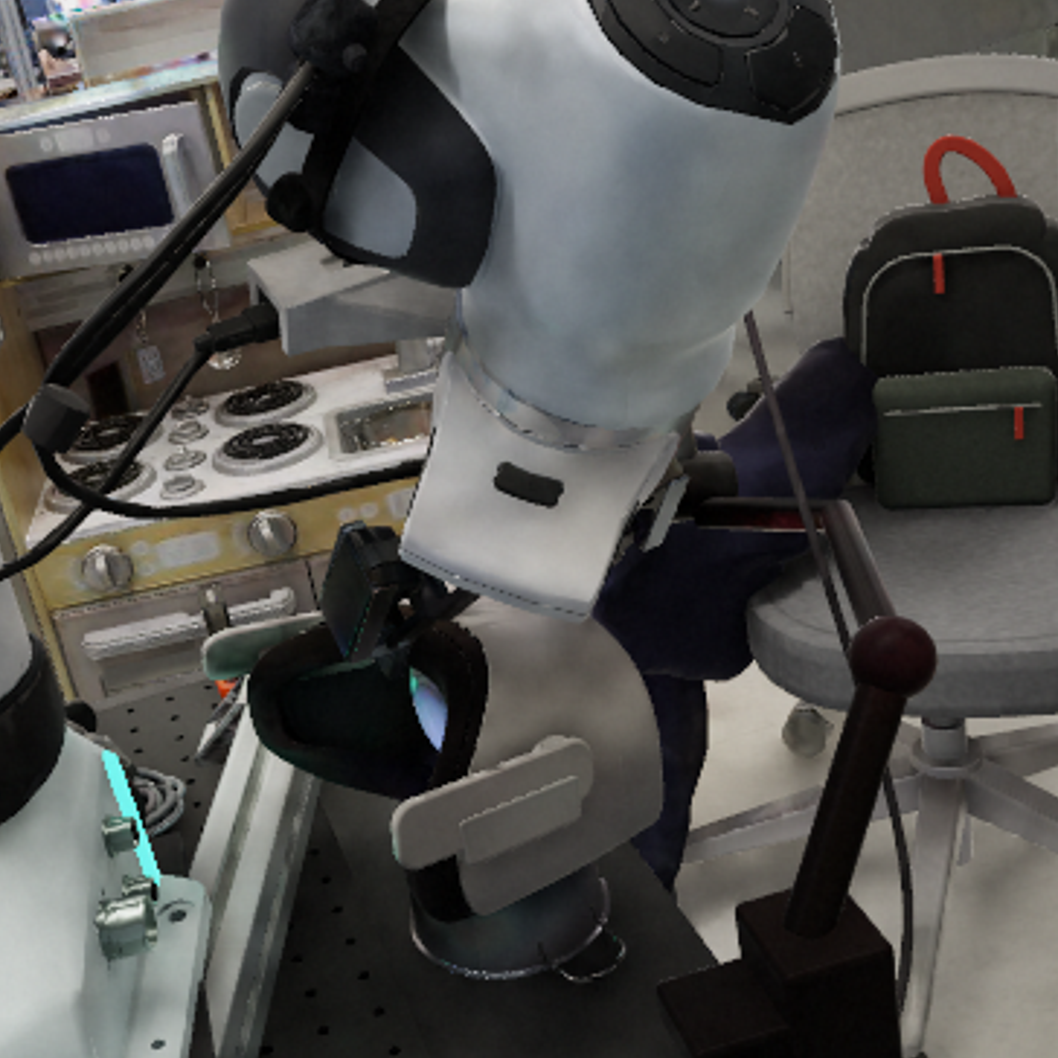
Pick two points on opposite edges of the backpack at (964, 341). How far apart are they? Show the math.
Physical size ≈ 37.3 cm
Edge pixels: (955, 136), (972, 508)
Apparent size = √((972 − 955)² + (508 − 136)²) = 372 px
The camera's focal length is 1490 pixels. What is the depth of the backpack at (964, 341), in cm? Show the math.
Depth = focal length × physical size / apparent size = 1490 × 37.3 / 372 = 149.4 cm
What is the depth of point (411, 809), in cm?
53.4
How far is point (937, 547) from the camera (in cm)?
148.6
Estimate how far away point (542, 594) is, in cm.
45.3
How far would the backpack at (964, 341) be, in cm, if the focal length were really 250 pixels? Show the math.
Depth = focal length × physical size / apparent size = 250 × 37.3 / 372 = 25.1 cm
